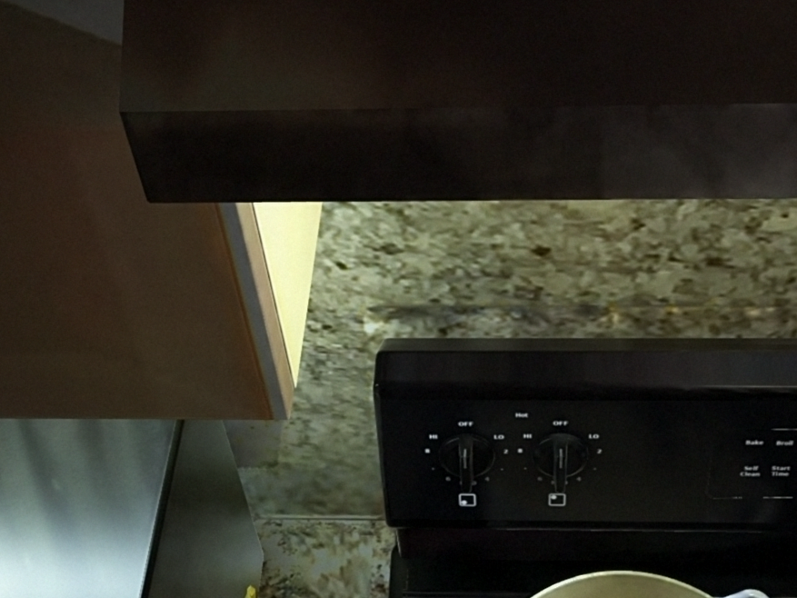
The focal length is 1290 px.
> What would you say the width of the burner knob @ x=558, y=451 is?
4.1 cm
> Checking: how far is the burner knob @ x=558, y=451 from my camera right now?
I'd estimate 98.3 cm.
